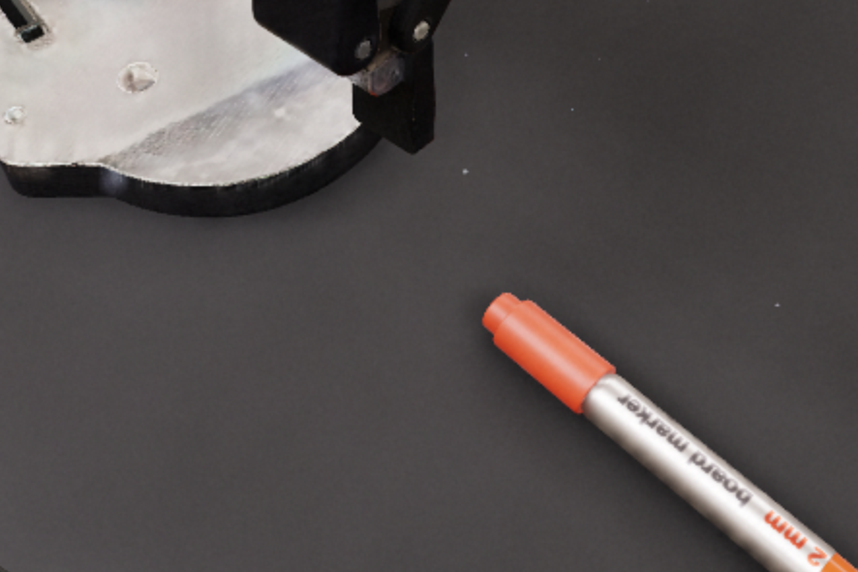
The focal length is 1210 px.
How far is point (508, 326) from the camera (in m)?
0.391
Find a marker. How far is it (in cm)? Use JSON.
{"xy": [669, 454], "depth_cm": 36.5}
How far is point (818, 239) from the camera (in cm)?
42.6
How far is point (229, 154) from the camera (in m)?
0.431
